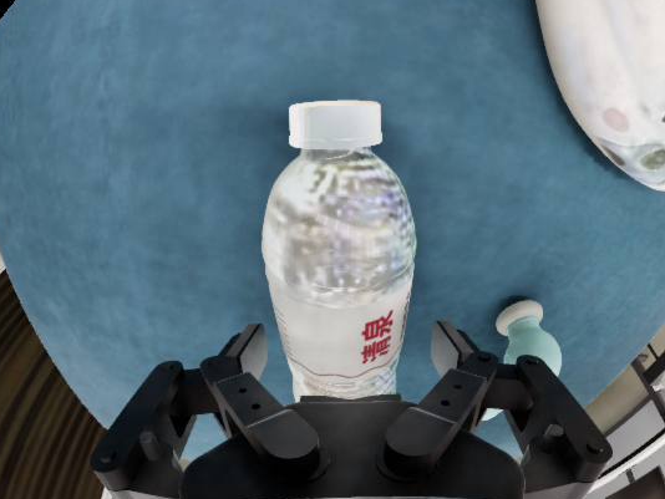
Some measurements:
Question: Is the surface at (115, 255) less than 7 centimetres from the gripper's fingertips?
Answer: no

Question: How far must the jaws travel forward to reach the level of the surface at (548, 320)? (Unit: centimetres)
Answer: 4 centimetres

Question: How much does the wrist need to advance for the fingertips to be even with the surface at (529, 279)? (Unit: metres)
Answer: 0.02 metres

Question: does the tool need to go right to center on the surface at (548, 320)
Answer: yes

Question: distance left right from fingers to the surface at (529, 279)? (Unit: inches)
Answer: right: 5 inches

